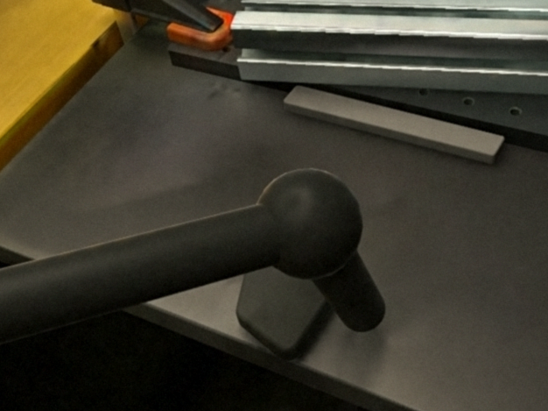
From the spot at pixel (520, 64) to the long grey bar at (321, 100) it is 4.4 in.
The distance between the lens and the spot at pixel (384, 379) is 13.6 in.
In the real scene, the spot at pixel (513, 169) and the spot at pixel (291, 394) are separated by 32.0 in, point to point.
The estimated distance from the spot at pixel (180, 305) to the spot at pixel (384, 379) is 4.0 in.
